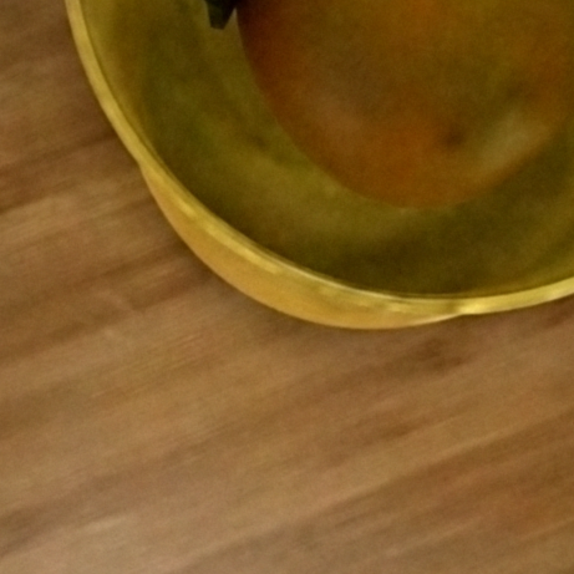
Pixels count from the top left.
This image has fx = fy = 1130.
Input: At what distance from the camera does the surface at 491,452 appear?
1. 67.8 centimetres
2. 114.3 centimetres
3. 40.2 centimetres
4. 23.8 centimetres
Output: 4.
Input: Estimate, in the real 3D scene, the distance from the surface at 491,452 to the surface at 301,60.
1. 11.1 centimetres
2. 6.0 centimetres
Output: 1.
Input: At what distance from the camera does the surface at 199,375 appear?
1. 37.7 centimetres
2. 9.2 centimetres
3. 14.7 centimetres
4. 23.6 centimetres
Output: 4.
